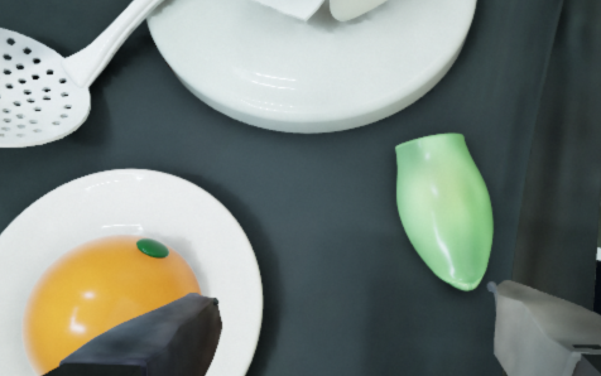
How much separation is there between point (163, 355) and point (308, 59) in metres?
0.134

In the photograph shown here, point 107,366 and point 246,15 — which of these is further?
point 246,15

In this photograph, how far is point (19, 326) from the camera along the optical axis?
0.166m

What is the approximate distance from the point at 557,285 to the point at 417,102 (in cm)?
8.8

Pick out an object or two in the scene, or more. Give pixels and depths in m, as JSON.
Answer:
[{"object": "toy skimmer", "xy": [48, 120], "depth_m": 0.186}]

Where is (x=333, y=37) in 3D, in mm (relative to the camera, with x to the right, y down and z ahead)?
(15, -58, 183)

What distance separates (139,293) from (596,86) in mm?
189

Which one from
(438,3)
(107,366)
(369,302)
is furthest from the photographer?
(438,3)

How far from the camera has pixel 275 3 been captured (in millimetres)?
165

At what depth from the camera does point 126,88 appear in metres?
0.204

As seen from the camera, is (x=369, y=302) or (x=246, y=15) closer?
(x=369, y=302)

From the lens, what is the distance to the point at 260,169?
0.183 meters

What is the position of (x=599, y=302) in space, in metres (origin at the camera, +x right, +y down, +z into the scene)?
(0.189, 0.072, 0.269)

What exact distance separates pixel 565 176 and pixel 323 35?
107 mm

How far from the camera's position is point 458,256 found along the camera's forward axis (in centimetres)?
15.4

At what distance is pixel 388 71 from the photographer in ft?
0.582

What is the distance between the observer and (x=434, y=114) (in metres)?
0.184

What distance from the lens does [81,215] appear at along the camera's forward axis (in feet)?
0.579
